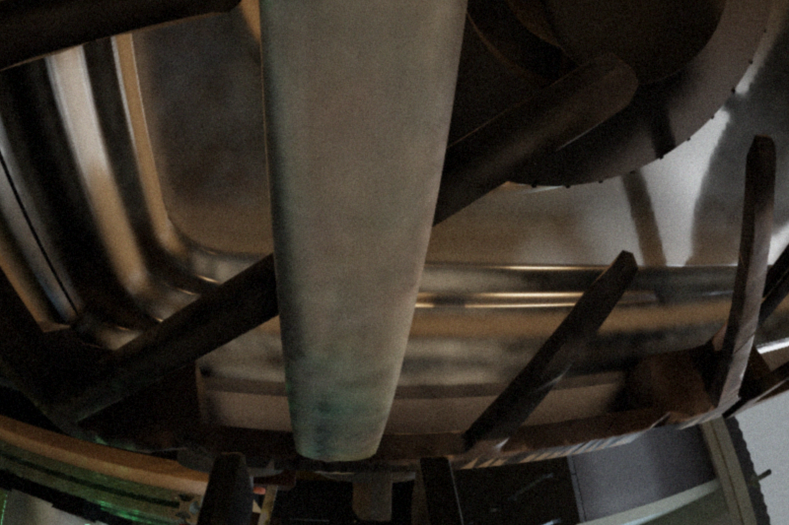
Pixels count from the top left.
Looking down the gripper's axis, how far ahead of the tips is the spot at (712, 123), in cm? 5.6
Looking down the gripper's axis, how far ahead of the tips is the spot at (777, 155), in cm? 5.9
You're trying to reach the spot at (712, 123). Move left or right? right
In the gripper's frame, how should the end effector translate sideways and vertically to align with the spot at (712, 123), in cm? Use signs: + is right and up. [+13.9, +8.3]
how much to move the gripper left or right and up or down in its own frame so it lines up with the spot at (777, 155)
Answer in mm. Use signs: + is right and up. [+196, +75]
